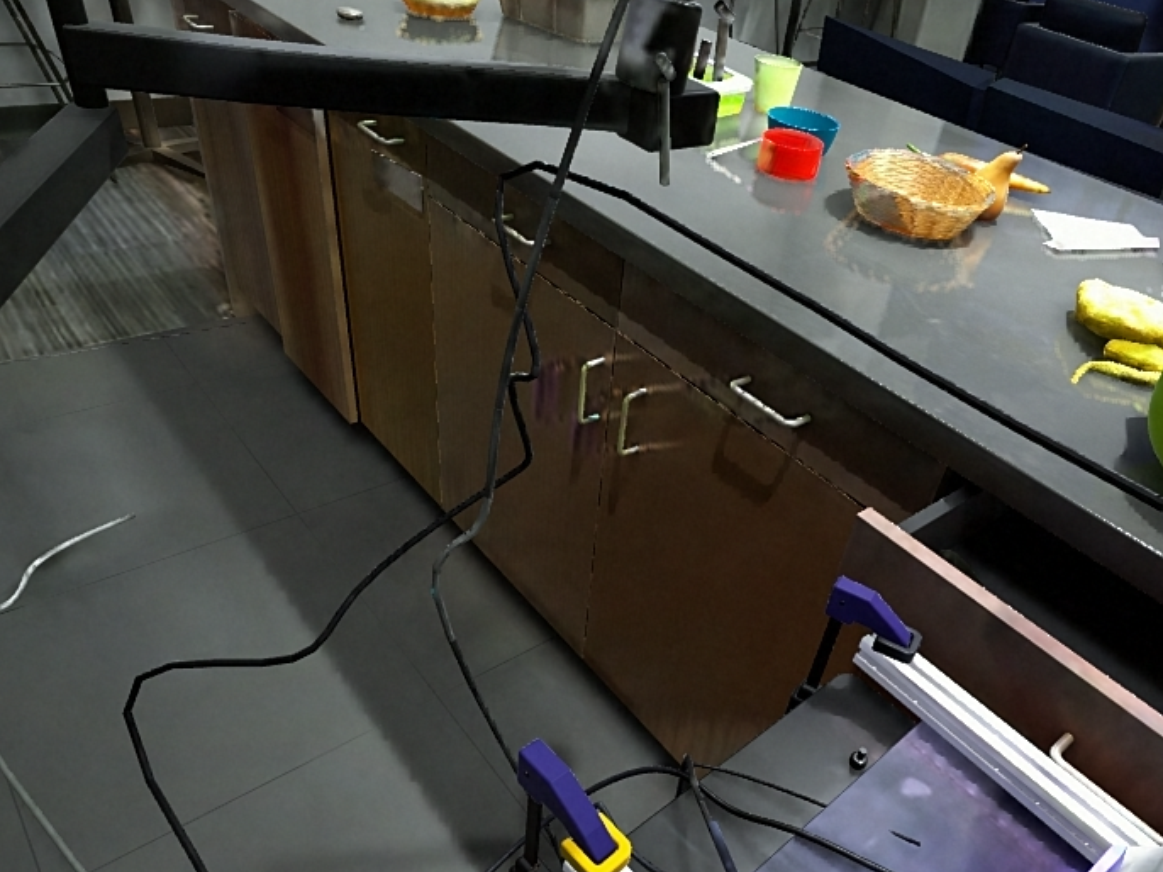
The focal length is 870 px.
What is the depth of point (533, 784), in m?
0.478
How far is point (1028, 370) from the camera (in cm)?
91.7
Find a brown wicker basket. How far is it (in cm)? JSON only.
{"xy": [906, 185], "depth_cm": 128.5}
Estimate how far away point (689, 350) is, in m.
1.077
